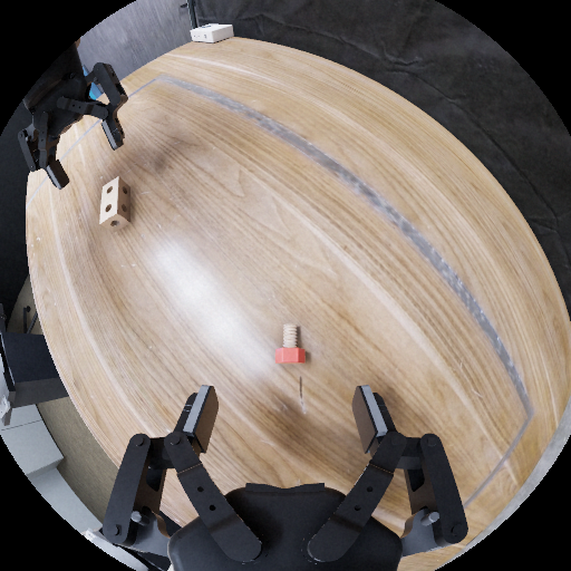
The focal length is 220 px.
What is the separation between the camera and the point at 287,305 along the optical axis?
201mm

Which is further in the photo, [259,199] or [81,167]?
[81,167]

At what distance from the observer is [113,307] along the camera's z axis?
0.661 ft

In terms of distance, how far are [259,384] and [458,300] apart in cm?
23.4

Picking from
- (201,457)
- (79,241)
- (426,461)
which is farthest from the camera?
(79,241)

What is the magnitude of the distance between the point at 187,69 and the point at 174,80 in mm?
54

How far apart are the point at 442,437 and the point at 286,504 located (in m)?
0.238

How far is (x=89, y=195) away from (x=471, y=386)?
59.5cm

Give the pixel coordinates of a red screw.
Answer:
(292, 355)

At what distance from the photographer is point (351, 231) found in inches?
8.41

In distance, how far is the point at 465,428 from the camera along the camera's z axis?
0.170m

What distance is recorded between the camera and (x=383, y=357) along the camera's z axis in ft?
0.626

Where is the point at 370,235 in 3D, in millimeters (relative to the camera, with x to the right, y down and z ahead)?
(88, -51, 213)

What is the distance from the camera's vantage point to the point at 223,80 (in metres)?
0.274

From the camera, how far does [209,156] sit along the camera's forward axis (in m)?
0.234

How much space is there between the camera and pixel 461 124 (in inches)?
8.98

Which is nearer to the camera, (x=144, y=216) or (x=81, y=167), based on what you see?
(x=144, y=216)

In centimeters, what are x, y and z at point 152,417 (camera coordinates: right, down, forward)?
(-14.4, 14.3, 17.9)

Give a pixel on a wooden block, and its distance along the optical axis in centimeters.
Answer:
[114,210], 19.1 centimeters
